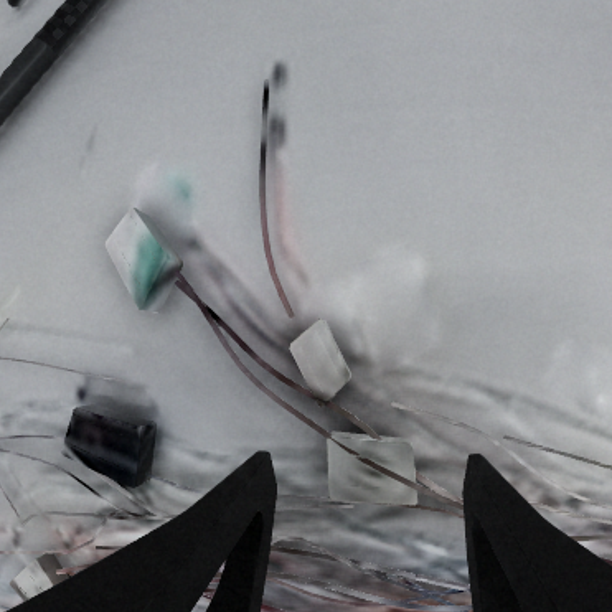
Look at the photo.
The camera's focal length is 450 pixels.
Question: At what distance from the camera does the black connector at [84, 442] appear? I need it in cm. Format: JSON
Answer: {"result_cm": 14.2}

Question: Distance of the spot at [220, 314] from the lens? I need it in cm. Format: JSON
Answer: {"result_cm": 15.0}

Question: Guess how far the spot at [47, 220] is from the lens. I need it in cm. Format: JSON
Answer: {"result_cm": 16.9}

Question: Is the dark grey tube at [22, 65] less than 8 centimetres away from where the picture was taken? Format: JSON
Answer: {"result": false}

Question: Say the depth of the spot at [437, 164]. I need it in cm. Format: JSON
Answer: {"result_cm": 14.2}

Question: I want to know how far the loose white connector at [385, 452] is from the camera. I need it in cm. Format: JSON
Answer: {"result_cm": 12.7}

Question: Estimate depth: the spot at [606, 71]. I need it in cm. Format: JSON
Answer: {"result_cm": 13.4}

Question: Is the spot at [584, 484] at less than 5 centimetres from the camera? Format: JSON
Answer: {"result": false}

